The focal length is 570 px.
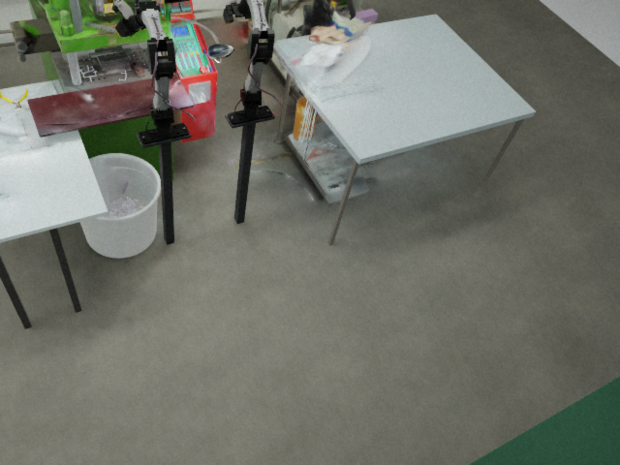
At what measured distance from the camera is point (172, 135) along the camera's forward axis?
7.831 ft

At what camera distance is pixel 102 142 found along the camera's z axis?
9.140ft

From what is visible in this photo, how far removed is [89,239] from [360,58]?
5.554 ft

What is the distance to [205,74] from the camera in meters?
2.755

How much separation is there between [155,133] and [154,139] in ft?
0.109

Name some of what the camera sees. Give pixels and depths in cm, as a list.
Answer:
- white cloth (341, 60): 300.2 cm

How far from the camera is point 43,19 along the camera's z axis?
259.9 centimetres

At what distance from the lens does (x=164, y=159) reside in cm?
247.7

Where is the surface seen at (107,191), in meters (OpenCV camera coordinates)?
(-1.061, -0.215, 2.957)

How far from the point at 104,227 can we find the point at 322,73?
4.334ft

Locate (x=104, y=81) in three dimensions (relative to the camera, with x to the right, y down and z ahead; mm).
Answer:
(-927, -678, 2547)

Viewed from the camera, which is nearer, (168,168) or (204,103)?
(168,168)

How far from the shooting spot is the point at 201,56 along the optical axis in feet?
9.186

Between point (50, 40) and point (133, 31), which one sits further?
point (50, 40)

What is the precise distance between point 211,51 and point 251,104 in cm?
27.7

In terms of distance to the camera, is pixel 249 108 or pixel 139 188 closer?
pixel 249 108

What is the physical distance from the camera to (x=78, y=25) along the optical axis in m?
2.317

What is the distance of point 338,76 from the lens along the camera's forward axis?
2.913 metres
